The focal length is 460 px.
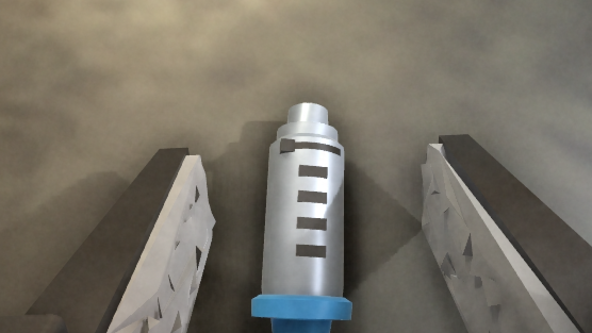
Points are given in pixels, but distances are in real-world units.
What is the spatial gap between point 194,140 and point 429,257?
4.7 cm

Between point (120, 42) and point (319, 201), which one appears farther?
point (120, 42)

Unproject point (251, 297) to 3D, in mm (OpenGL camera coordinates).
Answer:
(-7, -22, -79)

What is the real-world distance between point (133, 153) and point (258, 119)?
0.078 feet

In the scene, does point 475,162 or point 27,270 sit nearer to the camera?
point 475,162

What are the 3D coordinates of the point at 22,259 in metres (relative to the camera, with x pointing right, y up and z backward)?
(-0.048, -0.016, -0.082)

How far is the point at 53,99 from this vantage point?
90 millimetres

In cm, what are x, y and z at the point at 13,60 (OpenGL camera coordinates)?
(-5.6, 2.1, -9.2)

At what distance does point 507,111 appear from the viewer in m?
0.086

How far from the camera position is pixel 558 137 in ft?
0.276

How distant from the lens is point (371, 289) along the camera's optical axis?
79 mm

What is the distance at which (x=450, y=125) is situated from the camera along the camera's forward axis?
0.280ft

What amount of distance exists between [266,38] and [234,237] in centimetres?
3.9

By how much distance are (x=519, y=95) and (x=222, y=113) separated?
56 millimetres

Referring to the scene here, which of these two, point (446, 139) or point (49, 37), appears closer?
point (446, 139)

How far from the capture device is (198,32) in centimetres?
9.2

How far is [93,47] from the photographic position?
92 mm

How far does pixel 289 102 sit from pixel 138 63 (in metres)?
0.031

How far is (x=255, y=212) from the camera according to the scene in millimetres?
83

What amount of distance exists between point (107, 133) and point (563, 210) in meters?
0.084

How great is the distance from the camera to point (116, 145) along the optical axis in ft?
0.285
